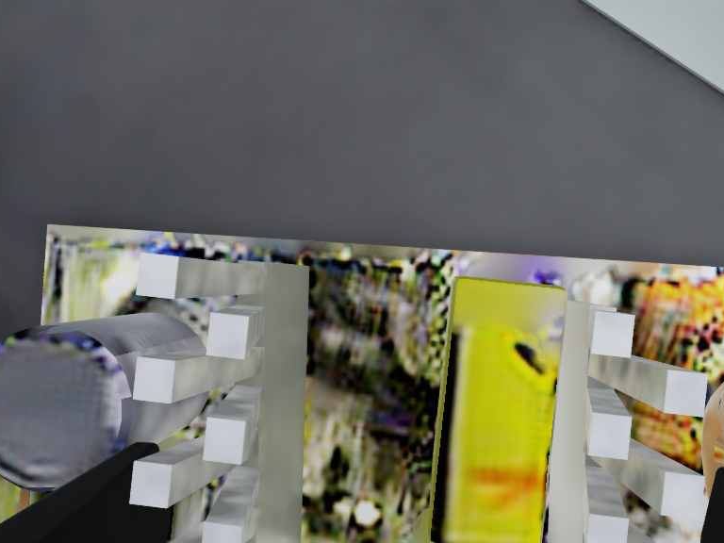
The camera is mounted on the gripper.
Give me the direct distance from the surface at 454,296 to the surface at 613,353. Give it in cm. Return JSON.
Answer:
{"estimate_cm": 2.3}
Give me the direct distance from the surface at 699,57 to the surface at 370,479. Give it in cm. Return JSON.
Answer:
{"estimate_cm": 8.9}
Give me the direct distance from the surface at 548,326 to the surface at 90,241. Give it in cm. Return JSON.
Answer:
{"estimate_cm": 8.5}
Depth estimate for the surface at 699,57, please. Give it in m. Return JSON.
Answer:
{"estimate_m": 0.135}
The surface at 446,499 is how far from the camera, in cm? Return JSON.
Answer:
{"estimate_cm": 9.6}
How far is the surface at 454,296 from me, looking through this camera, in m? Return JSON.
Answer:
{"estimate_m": 0.097}
